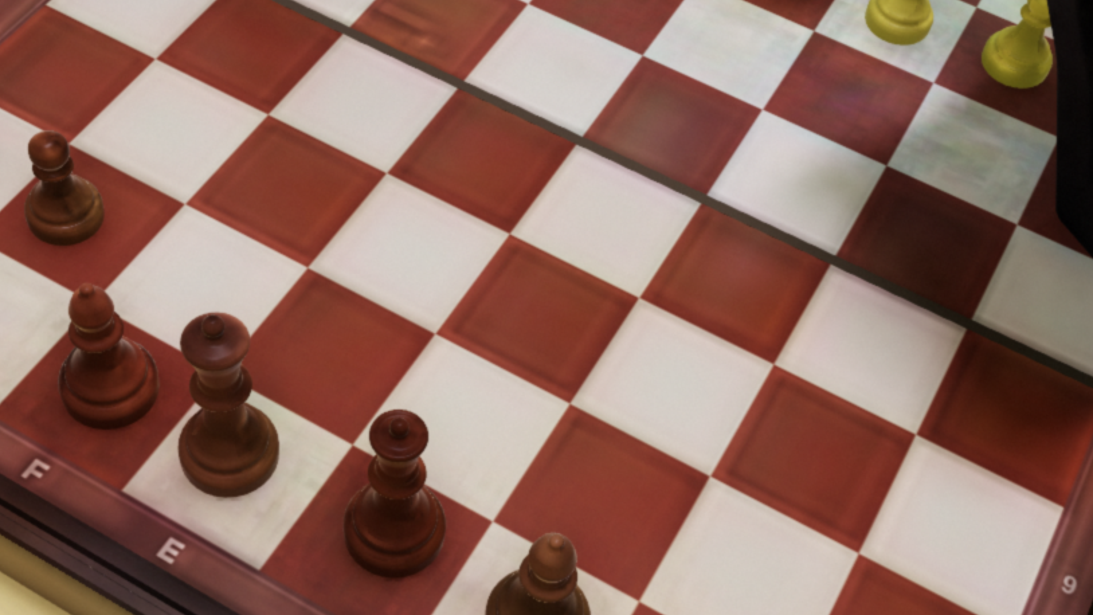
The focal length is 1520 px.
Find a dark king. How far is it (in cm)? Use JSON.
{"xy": [227, 454], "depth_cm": 22.8}
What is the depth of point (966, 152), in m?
0.29
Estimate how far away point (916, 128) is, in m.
0.29
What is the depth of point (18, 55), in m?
0.28
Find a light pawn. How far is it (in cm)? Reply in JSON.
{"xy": [1011, 46], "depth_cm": 29.3}
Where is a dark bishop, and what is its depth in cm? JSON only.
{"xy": [112, 380], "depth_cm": 23.3}
